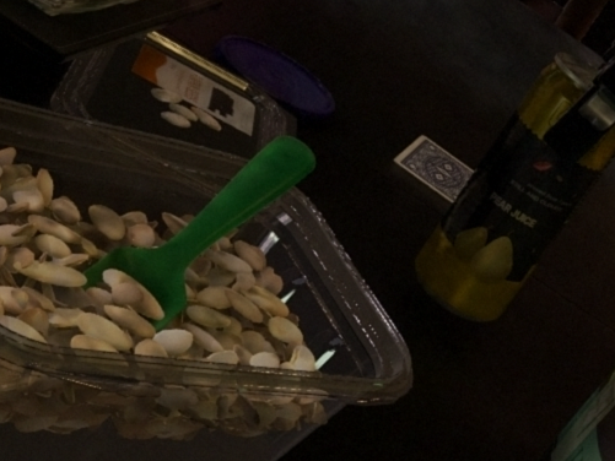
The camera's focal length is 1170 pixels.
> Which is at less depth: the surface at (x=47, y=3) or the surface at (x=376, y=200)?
the surface at (x=47, y=3)
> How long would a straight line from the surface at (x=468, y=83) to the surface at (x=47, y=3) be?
about 22.4 inches
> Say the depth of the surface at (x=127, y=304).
about 16.3 inches
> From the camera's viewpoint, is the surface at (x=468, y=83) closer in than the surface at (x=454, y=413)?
no
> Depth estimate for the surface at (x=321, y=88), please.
about 32.7 inches
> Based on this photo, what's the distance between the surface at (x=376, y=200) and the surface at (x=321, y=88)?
about 5.1 inches
